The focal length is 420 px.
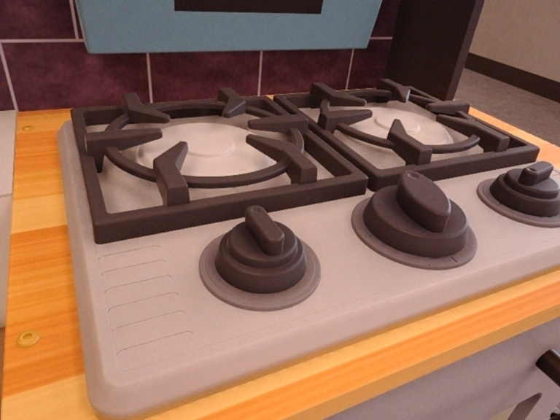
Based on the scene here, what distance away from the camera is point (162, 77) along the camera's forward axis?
1.114 feet

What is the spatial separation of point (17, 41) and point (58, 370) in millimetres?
245

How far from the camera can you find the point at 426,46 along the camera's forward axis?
379 millimetres

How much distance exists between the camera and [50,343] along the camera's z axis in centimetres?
14.6

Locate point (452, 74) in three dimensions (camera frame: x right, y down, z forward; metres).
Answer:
(0.146, -0.115, 0.359)

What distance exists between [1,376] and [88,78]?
20.7 centimetres

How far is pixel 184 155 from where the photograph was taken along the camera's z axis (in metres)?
0.21

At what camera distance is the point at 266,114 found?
275 millimetres

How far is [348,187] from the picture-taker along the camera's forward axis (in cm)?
22.0

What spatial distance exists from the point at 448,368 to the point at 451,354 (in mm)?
25

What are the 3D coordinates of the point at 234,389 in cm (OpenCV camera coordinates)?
(-1.5, 5.8, 13.8)

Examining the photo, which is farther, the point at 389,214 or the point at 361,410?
the point at 389,214

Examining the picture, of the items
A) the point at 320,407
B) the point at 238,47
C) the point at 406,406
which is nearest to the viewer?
the point at 320,407

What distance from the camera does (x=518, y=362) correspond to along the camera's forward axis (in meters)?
0.22

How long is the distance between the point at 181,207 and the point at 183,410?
0.08 m

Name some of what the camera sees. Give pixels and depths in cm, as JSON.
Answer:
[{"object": "knob", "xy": [262, 242], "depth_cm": 15.5}]

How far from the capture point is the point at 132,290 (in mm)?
154

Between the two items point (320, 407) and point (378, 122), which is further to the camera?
point (378, 122)
